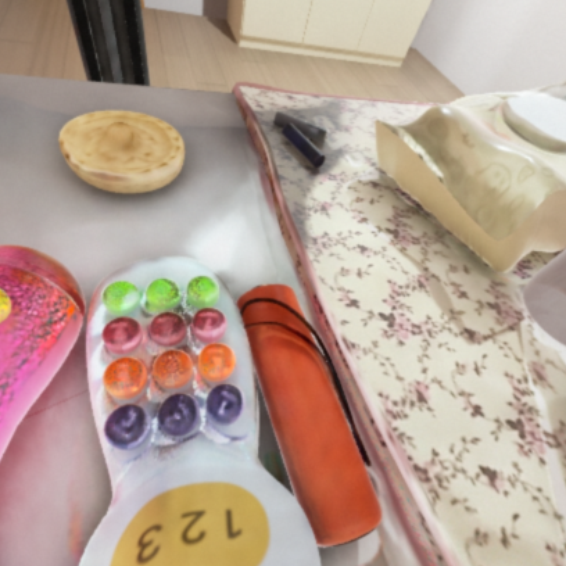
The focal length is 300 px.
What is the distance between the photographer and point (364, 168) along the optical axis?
0.256 metres

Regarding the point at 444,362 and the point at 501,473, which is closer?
the point at 501,473

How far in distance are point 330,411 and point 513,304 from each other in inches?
6.07

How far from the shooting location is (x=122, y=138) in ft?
0.637

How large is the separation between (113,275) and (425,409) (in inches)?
6.11

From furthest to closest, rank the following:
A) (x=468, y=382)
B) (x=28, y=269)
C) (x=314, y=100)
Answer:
(x=314, y=100) > (x=468, y=382) > (x=28, y=269)

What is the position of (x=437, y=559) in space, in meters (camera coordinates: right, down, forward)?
(0.059, 0.106, 0.111)

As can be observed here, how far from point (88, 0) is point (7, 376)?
60.1 cm

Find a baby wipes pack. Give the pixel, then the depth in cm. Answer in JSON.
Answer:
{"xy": [519, 189], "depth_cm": 18.6}

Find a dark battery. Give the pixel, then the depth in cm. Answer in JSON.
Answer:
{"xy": [297, 140], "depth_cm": 24.1}

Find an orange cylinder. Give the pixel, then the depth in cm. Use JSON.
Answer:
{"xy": [273, 341], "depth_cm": 13.1}

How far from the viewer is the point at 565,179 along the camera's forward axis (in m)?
0.183

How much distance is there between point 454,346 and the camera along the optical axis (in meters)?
0.169

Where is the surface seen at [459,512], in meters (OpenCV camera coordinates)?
(0.068, 0.090, 0.116)

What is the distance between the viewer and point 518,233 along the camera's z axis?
18.9 cm

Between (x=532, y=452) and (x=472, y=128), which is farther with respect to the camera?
(x=472, y=128)

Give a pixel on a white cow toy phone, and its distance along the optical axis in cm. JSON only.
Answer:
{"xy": [185, 378], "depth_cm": 10.4}

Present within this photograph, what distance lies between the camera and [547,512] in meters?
0.127

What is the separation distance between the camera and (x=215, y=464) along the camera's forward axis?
9.1 cm

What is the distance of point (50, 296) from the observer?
103 mm

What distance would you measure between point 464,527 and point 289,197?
0.189 m
